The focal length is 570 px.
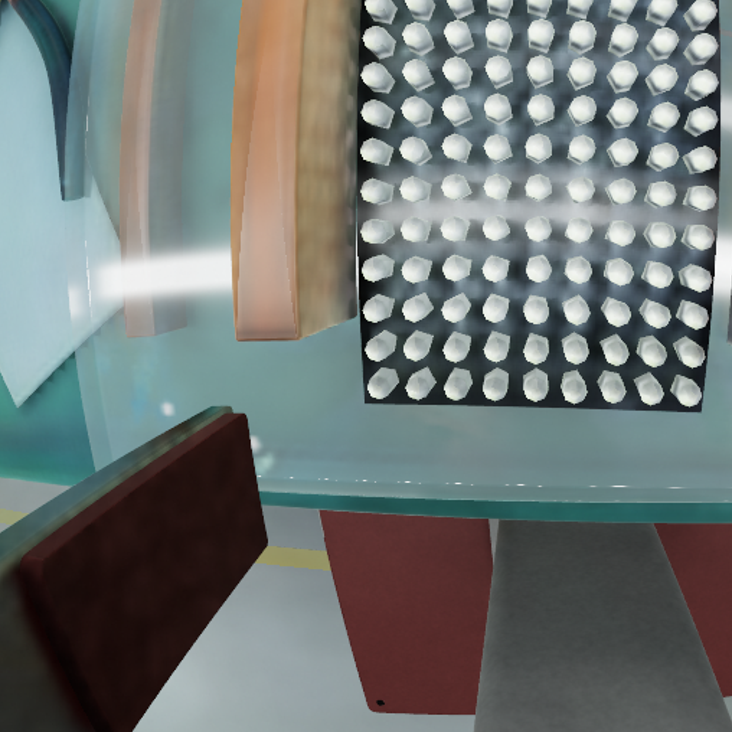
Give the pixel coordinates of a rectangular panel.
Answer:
(584, 291)

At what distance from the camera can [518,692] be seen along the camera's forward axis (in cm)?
26.5

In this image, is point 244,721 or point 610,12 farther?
point 244,721

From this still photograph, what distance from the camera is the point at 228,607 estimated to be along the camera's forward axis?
1.12 meters

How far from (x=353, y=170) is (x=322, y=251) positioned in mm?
23

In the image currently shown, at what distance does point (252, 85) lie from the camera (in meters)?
0.08

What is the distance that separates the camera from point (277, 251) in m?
0.09

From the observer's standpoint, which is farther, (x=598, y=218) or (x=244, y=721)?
(x=244, y=721)

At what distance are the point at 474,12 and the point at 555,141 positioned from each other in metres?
0.03

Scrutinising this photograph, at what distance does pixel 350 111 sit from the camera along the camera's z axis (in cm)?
10.3

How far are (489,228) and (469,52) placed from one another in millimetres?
35

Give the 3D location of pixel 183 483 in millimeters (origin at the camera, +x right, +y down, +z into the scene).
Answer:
(-22, 13, 64)

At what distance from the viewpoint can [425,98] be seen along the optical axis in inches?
3.90

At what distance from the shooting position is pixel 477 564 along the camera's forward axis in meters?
0.61

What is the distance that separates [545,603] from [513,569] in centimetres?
5.1

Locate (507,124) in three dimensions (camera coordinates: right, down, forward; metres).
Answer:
(0.024, -0.045, 0.096)

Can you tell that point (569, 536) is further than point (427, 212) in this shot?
Yes

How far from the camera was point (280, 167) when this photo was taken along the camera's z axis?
83mm
